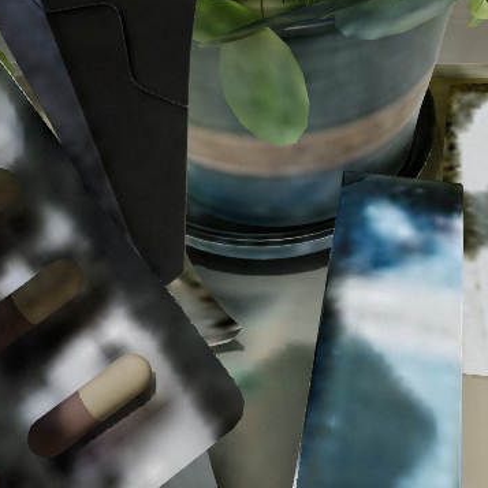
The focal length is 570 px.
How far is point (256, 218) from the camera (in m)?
0.234
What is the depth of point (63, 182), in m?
0.084
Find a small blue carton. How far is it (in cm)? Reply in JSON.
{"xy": [403, 342], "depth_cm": 16.9}
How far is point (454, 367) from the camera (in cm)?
16.5
